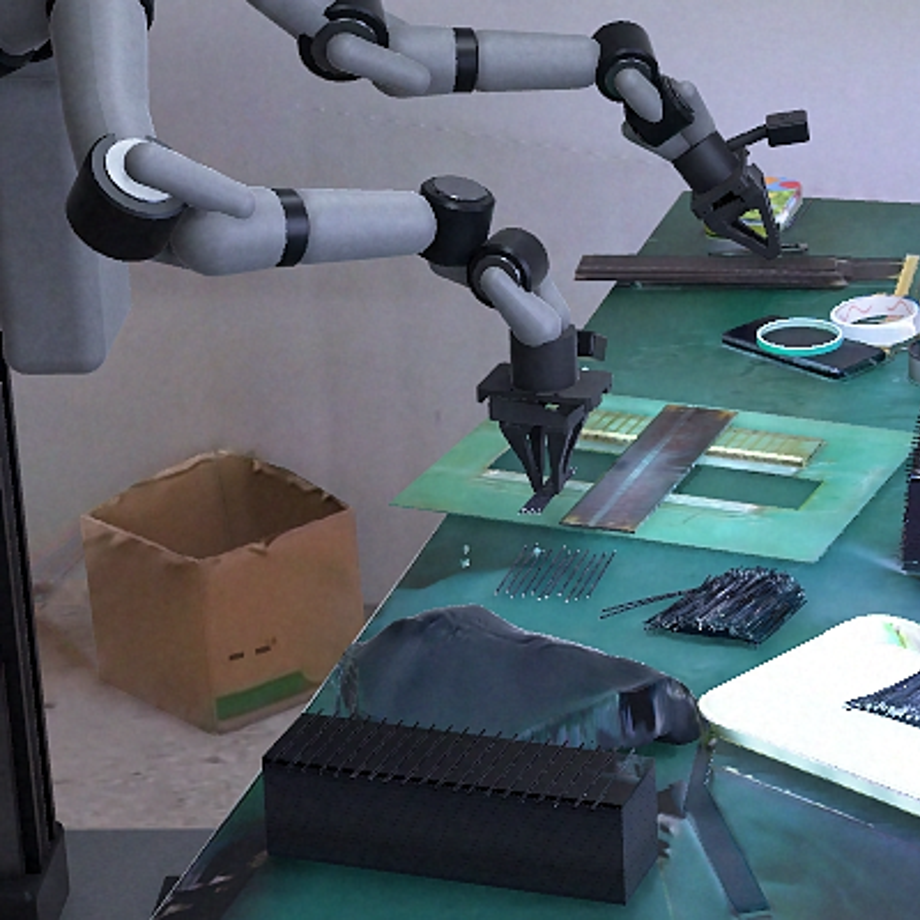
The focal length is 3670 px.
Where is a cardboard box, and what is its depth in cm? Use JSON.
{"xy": [261, 569], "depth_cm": 444.1}
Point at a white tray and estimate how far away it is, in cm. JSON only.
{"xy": [905, 773], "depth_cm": 272.2}
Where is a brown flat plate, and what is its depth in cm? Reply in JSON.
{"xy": [663, 461], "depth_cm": 326.4}
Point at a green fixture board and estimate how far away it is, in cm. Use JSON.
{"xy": [762, 442], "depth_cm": 330.7}
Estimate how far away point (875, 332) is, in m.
3.53
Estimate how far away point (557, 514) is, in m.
3.18
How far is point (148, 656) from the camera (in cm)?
450.2
